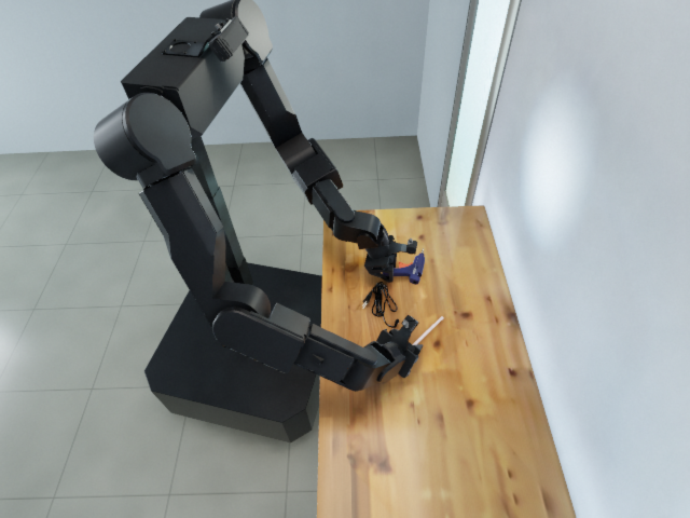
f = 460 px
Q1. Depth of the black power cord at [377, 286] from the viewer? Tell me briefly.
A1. Around 1.20 metres.

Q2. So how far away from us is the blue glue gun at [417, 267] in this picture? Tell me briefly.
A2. 1.24 metres or so.

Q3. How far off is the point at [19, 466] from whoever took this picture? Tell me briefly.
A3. I'd estimate 1.68 metres.

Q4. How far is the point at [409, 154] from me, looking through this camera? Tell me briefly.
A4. The depth is 2.71 metres.

